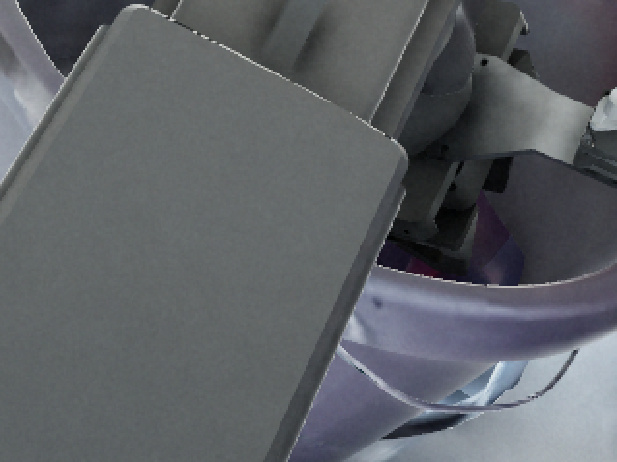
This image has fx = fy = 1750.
dist the surface at (596, 250) to the surface at (306, 211)? [centimetres] Format: JSON
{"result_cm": 32.0}

Need depth of the surface at (596, 250) from the camera. [centimetres] Format: JSON
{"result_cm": 70.8}

nearer the camera? the surface at (70, 432) or the surface at (364, 107)
Format: JSON
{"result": "surface at (70, 432)"}

Based on this photo, what's the distance between the surface at (291, 408) and the surface at (364, 107)? [centimetres] Format: JSON
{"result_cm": 11.6}

How far back from the lens is the surface at (306, 211)? [centimetres] Format: JSON
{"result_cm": 41.1}

What's the camera's distance to the surface at (89, 352)? [centimetres] Format: JSON
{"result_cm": 37.5}

